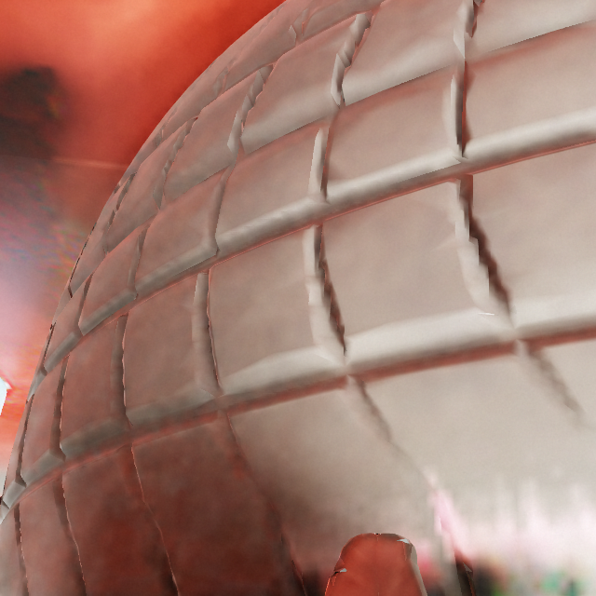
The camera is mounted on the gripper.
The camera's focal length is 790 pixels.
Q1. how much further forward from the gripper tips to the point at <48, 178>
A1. 26.1cm

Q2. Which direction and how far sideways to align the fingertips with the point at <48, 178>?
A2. 15.4cm left

